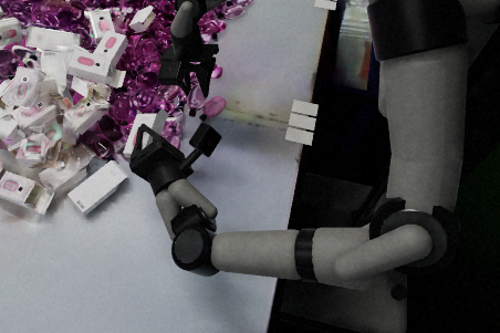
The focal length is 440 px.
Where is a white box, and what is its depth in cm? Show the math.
Position in the image: (104, 188)
Opposite edges: (75, 205), (122, 168)
Size in pixels = √((122 - 75)² + (205 - 168)²) = 60 px
Real size ≈ 11.4 cm
Distance = focal length · real size / size in pixels = 440 · 11.4 / 60 = 83.6 cm
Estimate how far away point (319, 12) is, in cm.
118.2
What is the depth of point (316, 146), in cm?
181.7
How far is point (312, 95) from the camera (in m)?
1.034
